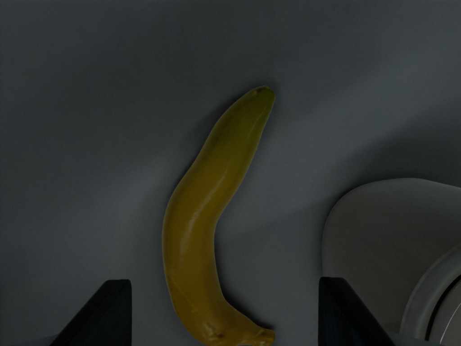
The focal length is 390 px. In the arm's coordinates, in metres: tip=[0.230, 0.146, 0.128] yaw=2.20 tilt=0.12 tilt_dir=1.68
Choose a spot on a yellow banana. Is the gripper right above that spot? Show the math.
Yellow banana: at (226, 151)
Where the gripper would land: (204, 193)
Offset right in the image ≈ 0.014 m
Offset up in the image ≈ 0.027 m
Image right, in the arm's axes = (cos(yaw), sin(yaw)) = (cos(2.20), sin(2.20)) = (-0.589, 0.808)
Image up, in the arm's axes = (-sin(yaw), cos(yaw)) = (-0.808, -0.589)
Move = offset right × image right + offset up × image up = 0.014 × (-0.589, 0.808) + 0.027 × (-0.808, -0.589) = (-0.030, -0.005) m
Target = tip + move = (0.230, 0.146) + (-0.030, -0.005) = (0.200, 0.141) m
Length of the move = √((-0.030)² + (-0.005)²) = 0.030 m
Lined up (within 0.02 m)? 0.030 ≥ 0.02, so no
